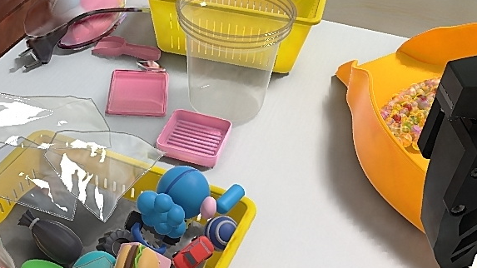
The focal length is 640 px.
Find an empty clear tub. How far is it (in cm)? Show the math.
Position in the image: (254, 32)
Edges: (183, 30), (273, 65)
Span in the image = √((273 - 183)² + (65 - 30)²) = 97 px
Real span ≈ 7.6 cm
Distance from the camera = focal length × real span / span in the image = 640 × 7.6 / 97 = 50.1 cm
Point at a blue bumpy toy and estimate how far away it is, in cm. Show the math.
Position in the image: (158, 207)
Edges: (139, 194), (183, 234)
Span in the image = √((183 - 139)² + (234 - 194)²) = 59 px
Real span ≈ 3.3 cm
Distance from the camera = focal length × real span / span in the image = 640 × 3.3 / 59 = 35.8 cm
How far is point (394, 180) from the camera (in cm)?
44.1
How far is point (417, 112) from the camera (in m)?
0.523
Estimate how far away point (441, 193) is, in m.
0.247
